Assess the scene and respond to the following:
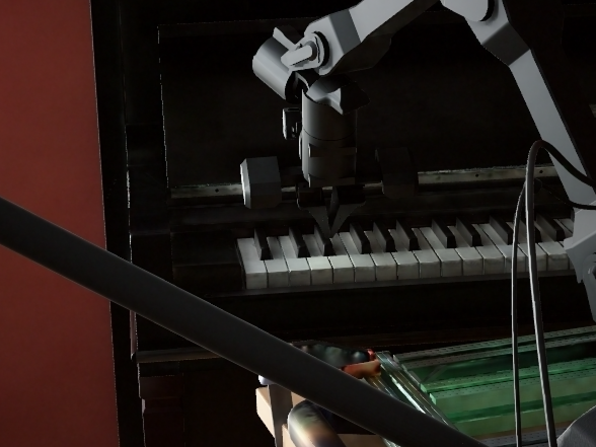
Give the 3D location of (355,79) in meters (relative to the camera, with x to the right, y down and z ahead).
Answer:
(0.068, -0.171, 2.014)

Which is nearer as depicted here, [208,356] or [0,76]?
[208,356]

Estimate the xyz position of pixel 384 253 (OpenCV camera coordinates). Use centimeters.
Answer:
(9.6, 3.4, 187.5)

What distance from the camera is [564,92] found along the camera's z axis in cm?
148.4

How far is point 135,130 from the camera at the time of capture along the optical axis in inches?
80.92

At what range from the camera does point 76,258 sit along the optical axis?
1011mm

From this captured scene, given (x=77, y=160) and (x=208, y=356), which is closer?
(x=208, y=356)

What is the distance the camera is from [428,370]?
147.1 cm

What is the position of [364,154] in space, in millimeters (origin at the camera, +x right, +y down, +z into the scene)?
(77, -80, 1970)

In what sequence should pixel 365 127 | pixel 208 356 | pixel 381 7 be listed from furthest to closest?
pixel 365 127 > pixel 208 356 > pixel 381 7

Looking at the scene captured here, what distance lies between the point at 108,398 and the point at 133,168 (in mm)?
666

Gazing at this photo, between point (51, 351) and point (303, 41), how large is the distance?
1.001 m

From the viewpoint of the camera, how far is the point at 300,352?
1.051 meters

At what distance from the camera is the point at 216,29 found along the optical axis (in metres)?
1.981

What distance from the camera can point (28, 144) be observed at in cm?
246.7

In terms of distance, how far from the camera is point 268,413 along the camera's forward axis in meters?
1.506

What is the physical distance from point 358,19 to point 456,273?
330mm

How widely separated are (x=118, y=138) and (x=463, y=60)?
16.88 inches

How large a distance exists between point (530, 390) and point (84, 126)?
119.6 centimetres

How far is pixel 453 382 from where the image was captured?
1430mm

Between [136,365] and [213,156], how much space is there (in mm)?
340

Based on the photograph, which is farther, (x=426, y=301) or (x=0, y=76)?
(x=0, y=76)

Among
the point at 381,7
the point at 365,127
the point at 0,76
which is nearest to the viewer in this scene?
the point at 381,7
